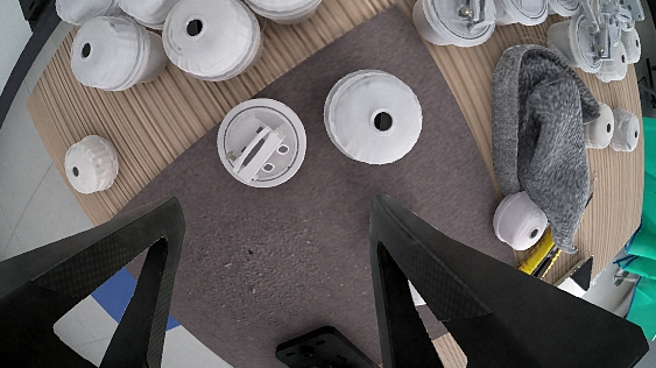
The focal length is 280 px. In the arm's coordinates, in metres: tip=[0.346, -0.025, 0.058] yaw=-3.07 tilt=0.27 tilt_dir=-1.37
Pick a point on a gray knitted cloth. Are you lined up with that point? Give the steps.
Gray knitted cloth: at (533, 114)
Spot straight below the gripper: (289, 161)
Gap right in the picture ≈ 0.175 m
Gap up in the picture ≈ 0.035 m
Picture right, in the arm's axes = (cos(yaw), sin(yaw)) = (cos(-3.07), sin(-3.07)) = (-0.997, -0.072)
Picture up, in the arm's axes = (-sin(yaw), cos(yaw)) = (0.072, -0.997)
Move = gap right * picture right + gap up * picture up = 0.175 * (-0.997, -0.072) + 0.035 * (0.072, -0.997) = (-0.172, -0.047) m
Goal = tip + move = (0.346, -0.025) + (-0.172, -0.047) = (0.174, -0.072) m
Length of the move = sqrt((-0.172)^2 + (-0.047)^2) = 0.178 m
Lined up (within 0.02 m)? 0.178 >= 0.02, so no
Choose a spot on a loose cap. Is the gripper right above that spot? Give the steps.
Loose cap: at (83, 170)
Spot straight below the gripper: (289, 161)
Gap right in the picture ≈ -0.164 m
Gap up in the picture ≈ -0.009 m
Picture right, in the arm's axes = (cos(yaw), sin(yaw)) = (cos(-3.07), sin(-3.07)) = (-0.997, -0.072)
Picture up, in the arm's axes = (-sin(yaw), cos(yaw)) = (0.072, -0.997)
Move = gap right * picture right + gap up * picture up = -0.164 * (-0.997, -0.072) + (-0.009) * (0.072, -0.997) = (0.163, 0.021) m
Goal = tip + move = (0.346, -0.025) + (0.163, 0.021) = (0.509, -0.004) m
Length of the move = sqrt(0.163^2 + 0.021^2) = 0.164 m
Lined up (within 0.02 m)? 0.164 >= 0.02, so no
